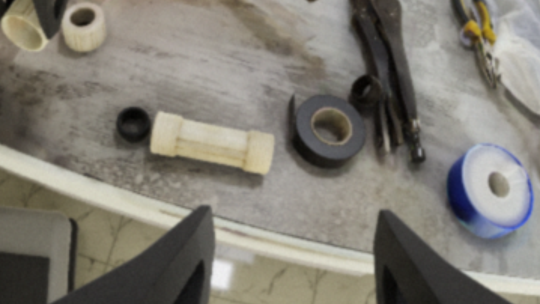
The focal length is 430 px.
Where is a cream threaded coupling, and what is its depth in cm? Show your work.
Location: (197, 137)
Opposite edges: (152, 131), (272, 155)
Size in pixels = sqrt((272 - 152)**2 + (155 - 131)**2) = 122 px
True size ~ 8.7 cm
Distance = focal length * true size / size in pixels = 430 * 8.7 / 122 = 30.7 cm
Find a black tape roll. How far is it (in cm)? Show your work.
Location: (322, 152)
Opposite edges: (288, 129), (365, 135)
Size in pixels = sqrt((365 - 288)**2 + (135 - 129)**2) = 77 px
True size ~ 6.3 cm
Distance = focal length * true size / size in pixels = 430 * 6.3 / 77 = 35.2 cm
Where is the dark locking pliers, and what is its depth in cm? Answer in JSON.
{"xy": [373, 27], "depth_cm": 43.1}
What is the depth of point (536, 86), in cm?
41.2
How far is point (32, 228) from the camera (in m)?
0.94
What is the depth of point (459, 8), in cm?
49.6
